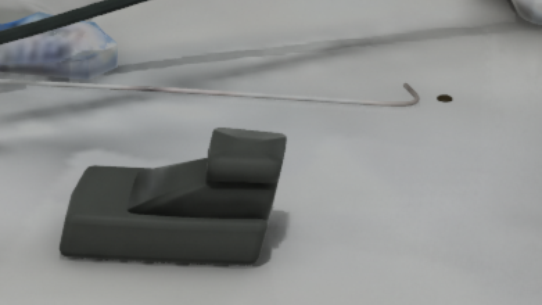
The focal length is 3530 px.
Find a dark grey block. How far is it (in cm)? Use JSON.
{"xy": [130, 208], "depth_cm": 187.8}
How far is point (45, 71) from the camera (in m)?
2.08
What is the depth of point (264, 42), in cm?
212.4
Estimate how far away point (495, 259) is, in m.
1.88
